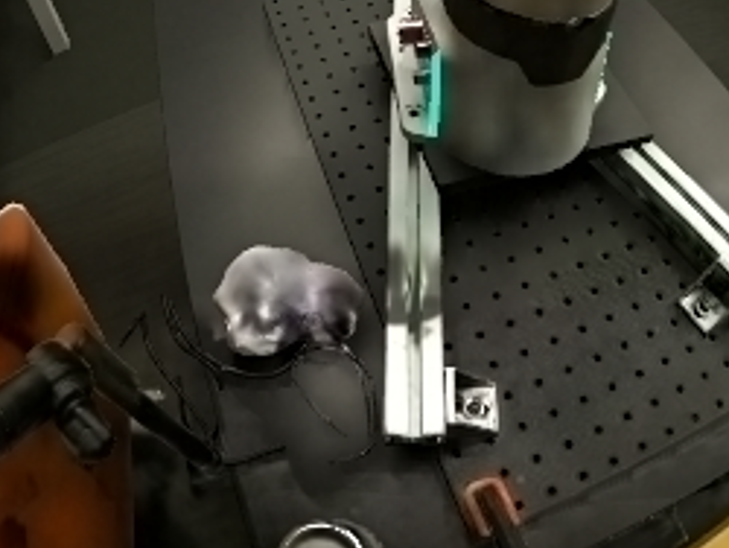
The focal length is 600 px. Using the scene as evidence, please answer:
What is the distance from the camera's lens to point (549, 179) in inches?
19.83

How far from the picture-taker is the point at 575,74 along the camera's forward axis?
1.216 ft

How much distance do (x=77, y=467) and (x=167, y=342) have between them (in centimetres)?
68.5

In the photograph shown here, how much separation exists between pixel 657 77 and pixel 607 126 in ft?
0.629

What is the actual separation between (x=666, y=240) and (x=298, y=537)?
38.0 centimetres

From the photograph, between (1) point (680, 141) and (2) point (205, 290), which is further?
(1) point (680, 141)

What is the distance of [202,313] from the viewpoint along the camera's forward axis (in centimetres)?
47.1

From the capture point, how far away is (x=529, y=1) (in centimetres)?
31.9

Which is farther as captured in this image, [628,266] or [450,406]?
[628,266]

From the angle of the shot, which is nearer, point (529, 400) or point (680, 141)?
point (529, 400)

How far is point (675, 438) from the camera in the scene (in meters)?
0.388

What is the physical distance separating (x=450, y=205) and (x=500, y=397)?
6.66 inches

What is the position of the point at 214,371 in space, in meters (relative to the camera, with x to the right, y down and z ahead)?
(-0.113, 0.074, 0.437)

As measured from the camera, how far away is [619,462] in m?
0.384

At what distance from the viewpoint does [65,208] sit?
1476 mm

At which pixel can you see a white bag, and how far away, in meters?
(258, 292), 0.426 meters

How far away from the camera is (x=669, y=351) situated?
0.421 m

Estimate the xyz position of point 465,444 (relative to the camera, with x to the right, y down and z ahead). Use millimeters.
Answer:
(68, 119, 400)
